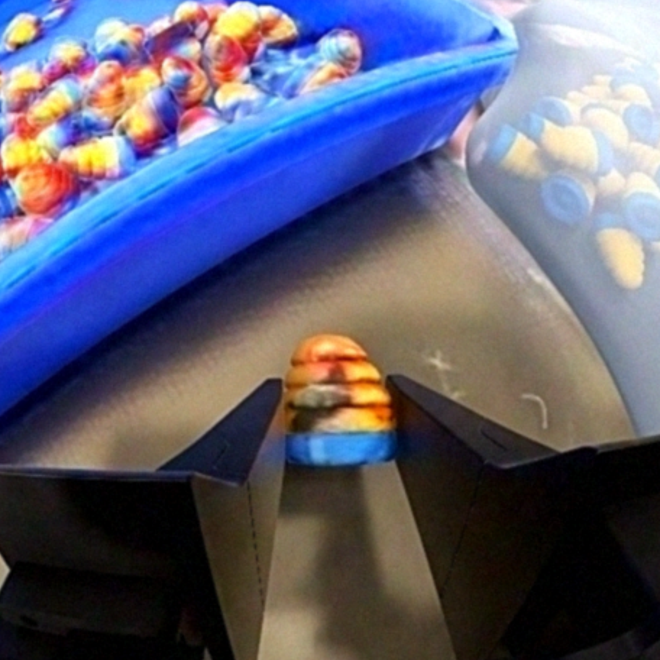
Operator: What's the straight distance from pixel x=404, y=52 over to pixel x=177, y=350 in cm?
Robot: 17.8
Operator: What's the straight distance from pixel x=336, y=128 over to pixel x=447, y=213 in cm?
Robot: 8.1
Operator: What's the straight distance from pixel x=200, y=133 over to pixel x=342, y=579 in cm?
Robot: 17.5
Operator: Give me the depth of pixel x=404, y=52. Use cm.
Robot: 18.5
